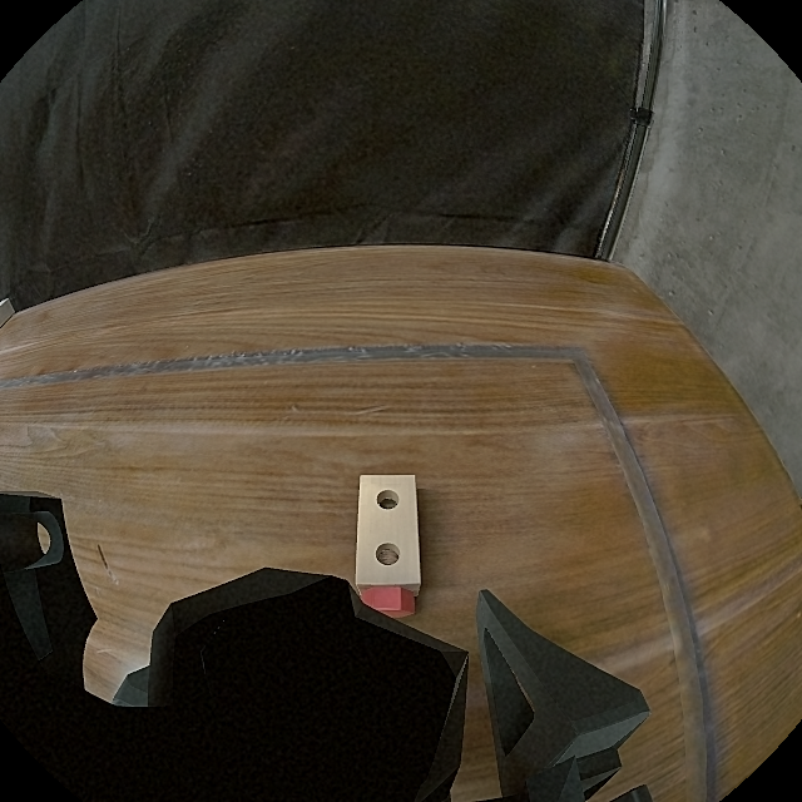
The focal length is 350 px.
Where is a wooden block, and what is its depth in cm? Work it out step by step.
Position in the image: (394, 524)
Edge pixels: (357, 535), (418, 535)
Size in pixels = 418 − 357 = 61 px
Real size ≈ 3.0 cm
Distance from the camera = focal length × real size / size in pixels = 350 × 3.0 / 61 = 17.2 cm
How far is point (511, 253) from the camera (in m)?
0.479
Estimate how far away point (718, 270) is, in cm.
30.6
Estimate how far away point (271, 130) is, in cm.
36.2
